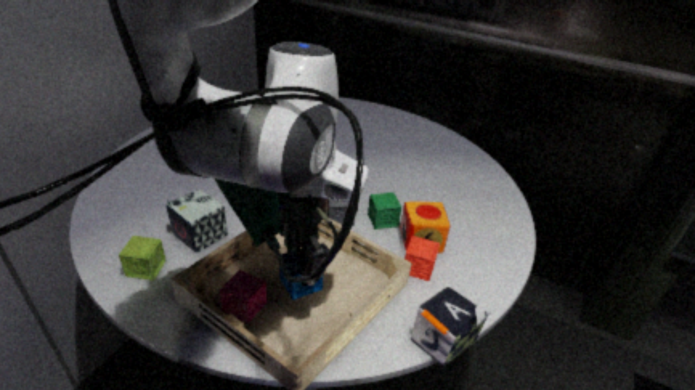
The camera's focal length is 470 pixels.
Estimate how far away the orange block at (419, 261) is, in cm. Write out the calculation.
Actual size ≈ 7.5 cm
Edge pixels: (415, 277), (425, 239)
Size in the image = √((425 - 415)² + (277 - 239)²) = 39 px
Depth = focal length × actual size / size in the image = 470 × 7.5 / 39 = 90.4 cm
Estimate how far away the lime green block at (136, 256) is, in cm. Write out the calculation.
Actual size ≈ 8.5 cm
Edge pixels: (119, 254), (166, 261)
Size in the image = √((166 - 119)² + (261 - 254)²) = 48 px
Depth = focal length × actual size / size in the image = 470 × 8.5 / 48 = 83.2 cm
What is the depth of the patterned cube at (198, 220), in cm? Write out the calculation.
Actual size ≈ 10.5 cm
Edge pixels: (188, 194), (208, 245)
Size in the image = √((208 - 188)² + (245 - 194)²) = 55 px
Depth = focal length × actual size / size in the image = 470 × 10.5 / 55 = 89.7 cm
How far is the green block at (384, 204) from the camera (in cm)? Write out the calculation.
Actual size ≈ 7.4 cm
Edge pixels: (384, 192), (384, 227)
Size in the image = 227 - 192 = 35 px
Depth = focal length × actual size / size in the image = 470 × 7.4 / 35 = 99.4 cm
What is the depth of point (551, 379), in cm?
158.4
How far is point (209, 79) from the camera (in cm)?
150.7
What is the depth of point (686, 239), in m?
1.39
